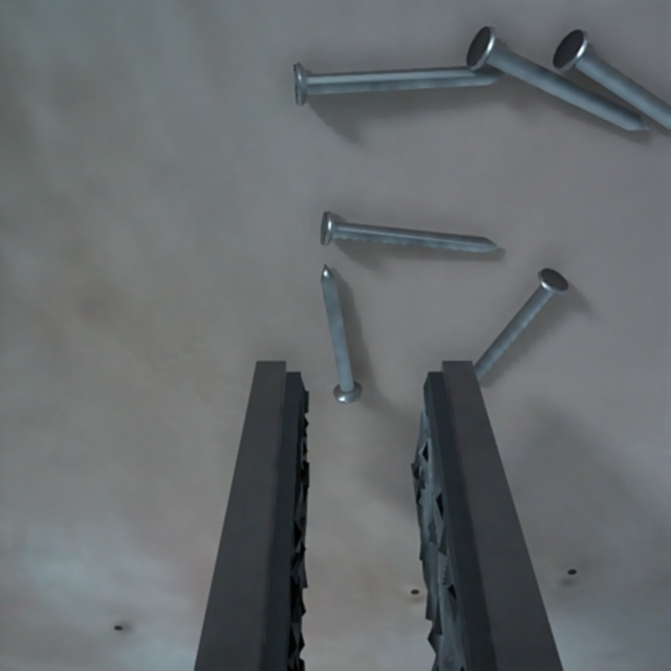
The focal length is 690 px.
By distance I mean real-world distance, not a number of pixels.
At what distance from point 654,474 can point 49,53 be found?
0.117m

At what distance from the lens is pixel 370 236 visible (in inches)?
3.49

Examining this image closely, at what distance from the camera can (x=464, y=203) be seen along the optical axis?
0.089m

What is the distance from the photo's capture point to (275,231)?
0.300 ft

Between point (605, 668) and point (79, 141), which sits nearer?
point (79, 141)

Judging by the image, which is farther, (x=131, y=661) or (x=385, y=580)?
(x=131, y=661)

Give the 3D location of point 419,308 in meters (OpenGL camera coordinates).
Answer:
(0.012, 0.004, -0.100)

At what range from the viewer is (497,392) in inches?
4.40

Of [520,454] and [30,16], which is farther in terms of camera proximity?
[520,454]

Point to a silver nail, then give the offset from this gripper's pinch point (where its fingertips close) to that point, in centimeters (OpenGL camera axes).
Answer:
[353, 393], offset (-0.1, 0.4, -0.6)

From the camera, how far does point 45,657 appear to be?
0.173 m

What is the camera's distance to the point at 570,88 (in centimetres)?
7.7

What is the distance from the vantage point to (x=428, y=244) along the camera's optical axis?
0.090m

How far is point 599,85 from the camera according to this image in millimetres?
79

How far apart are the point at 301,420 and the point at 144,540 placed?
0.227 feet

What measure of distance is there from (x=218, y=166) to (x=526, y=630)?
0.202ft

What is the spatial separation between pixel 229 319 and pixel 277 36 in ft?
0.134

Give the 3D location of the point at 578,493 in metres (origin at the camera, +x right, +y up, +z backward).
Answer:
(0.045, -0.029, -0.130)
